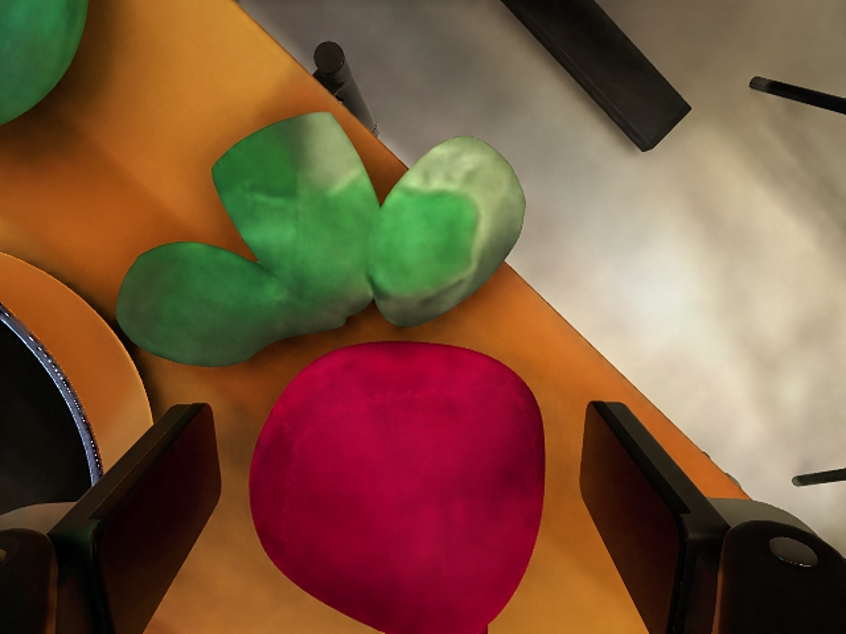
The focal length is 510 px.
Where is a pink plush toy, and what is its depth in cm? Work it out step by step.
Pixel: (387, 440)
Opposite edges: (248, 487), (544, 487)
Apparent size = 544 - 248 = 296 px
Real size ≈ 5.8 cm
Distance = focal length · real size / apparent size = 510 · 5.8 / 296 = 10.0 cm
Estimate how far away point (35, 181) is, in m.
0.121
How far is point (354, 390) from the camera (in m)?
0.097
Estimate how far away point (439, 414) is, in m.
0.096
